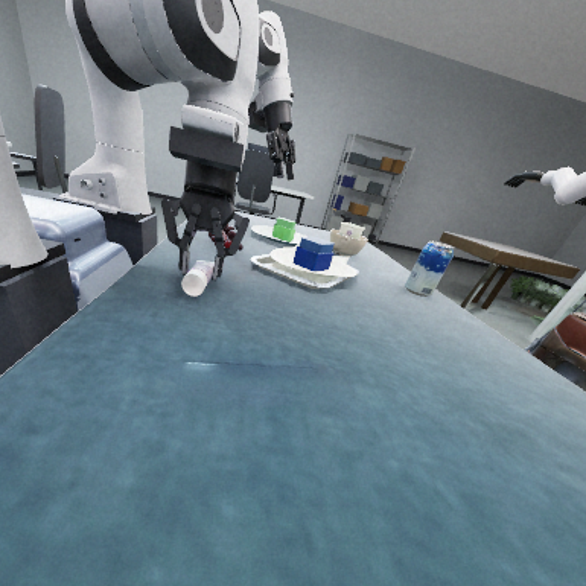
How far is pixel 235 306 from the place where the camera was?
1.438ft

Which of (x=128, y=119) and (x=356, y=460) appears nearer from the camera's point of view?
(x=356, y=460)

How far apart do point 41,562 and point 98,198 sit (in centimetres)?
86.4

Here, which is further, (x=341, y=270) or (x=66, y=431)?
(x=341, y=270)

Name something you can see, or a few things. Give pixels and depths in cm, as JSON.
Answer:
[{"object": "blue toy block", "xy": [314, 250], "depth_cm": 68.8}]

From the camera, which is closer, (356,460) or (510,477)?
(356,460)

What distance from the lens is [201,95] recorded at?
43.8 centimetres

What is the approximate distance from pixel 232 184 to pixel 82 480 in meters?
0.421

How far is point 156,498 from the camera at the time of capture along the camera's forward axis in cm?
14.1

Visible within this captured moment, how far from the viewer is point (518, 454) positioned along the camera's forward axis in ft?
0.905

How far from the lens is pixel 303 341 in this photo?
387 millimetres

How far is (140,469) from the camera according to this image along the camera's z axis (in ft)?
0.511

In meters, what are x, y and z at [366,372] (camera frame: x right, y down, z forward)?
(0.086, 0.108, 0.352)

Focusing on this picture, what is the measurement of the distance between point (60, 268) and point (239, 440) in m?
0.439

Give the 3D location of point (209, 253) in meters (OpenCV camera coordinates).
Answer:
(-0.197, -0.065, 0.671)

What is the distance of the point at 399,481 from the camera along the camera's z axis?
0.204 metres

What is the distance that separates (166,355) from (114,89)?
707 mm

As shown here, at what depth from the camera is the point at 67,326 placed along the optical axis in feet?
0.934
